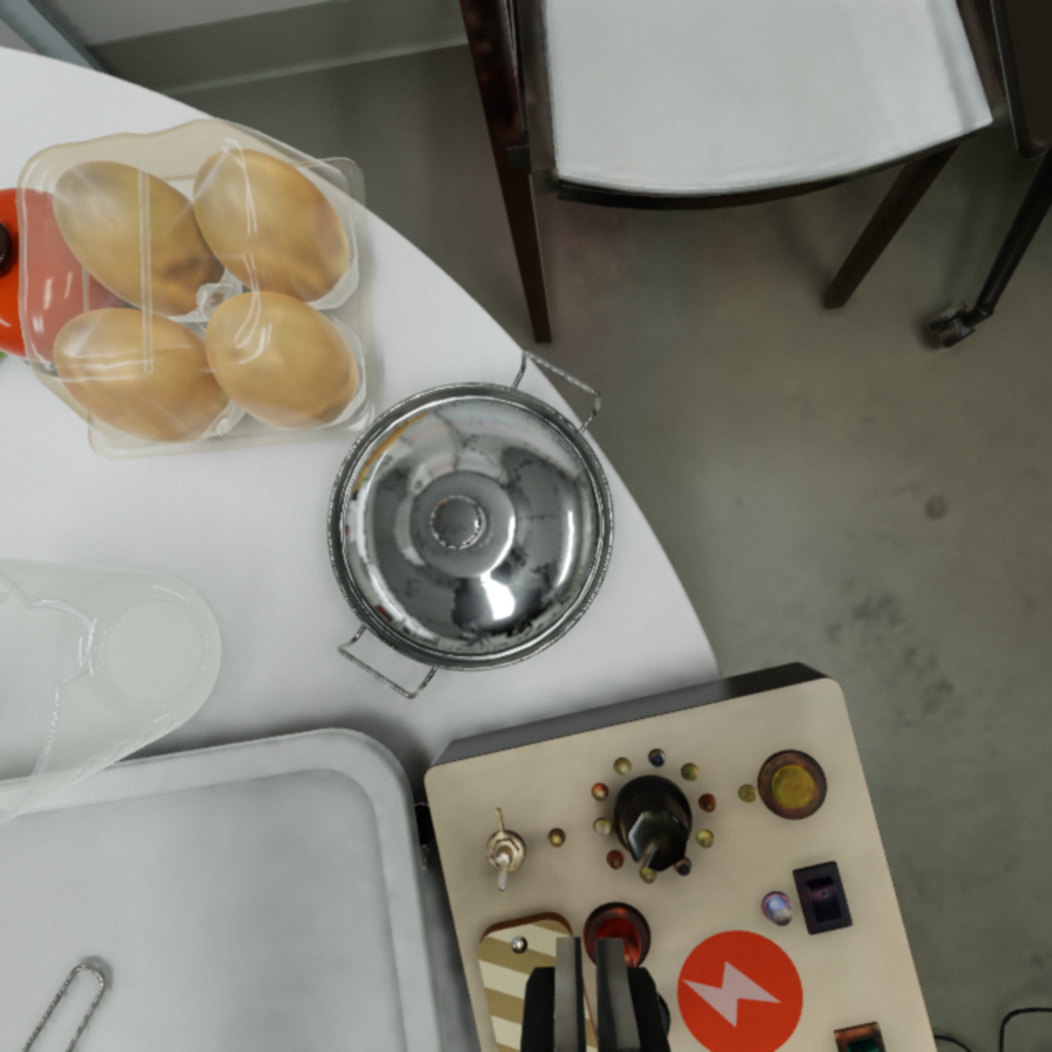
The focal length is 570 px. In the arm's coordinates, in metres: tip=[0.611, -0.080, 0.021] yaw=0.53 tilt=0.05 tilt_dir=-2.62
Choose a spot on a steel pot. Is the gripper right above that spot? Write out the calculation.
Steel pot: pixel (365, 619)
Spot straight below the gripper: (588, 871)
Offset right in the picture ≈ -0.077 m
Offset up in the picture ≈ 0.087 m
Picture right, in the arm's axes = (cos(yaw), sin(yaw)) = (cos(0.53), sin(0.53)) = (0.863, 0.506)
Picture up, in the arm's axes = (-sin(yaw), cos(yaw)) = (-0.506, 0.863)
Move = offset right · picture right + offset up · picture up = -0.077 · (0.863, 0.506) + 0.087 · (-0.506, 0.863) = (-0.110, 0.036) m
New position = tip + move = (0.611, -0.080) + (-0.110, 0.036) = (0.501, -0.044) m
Length of the move = √((-0.110)² + 0.036²) = 0.116 m
Lined up (within 0.02 m)? 0.116 ≥ 0.02, so no
